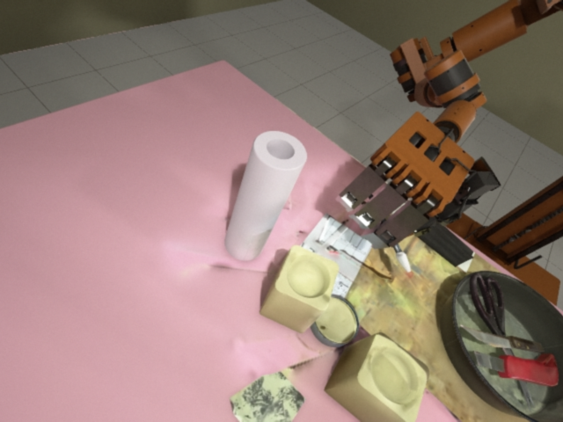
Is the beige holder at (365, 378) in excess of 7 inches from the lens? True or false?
true

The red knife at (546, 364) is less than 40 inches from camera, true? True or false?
true

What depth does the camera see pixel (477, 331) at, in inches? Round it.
19 inches

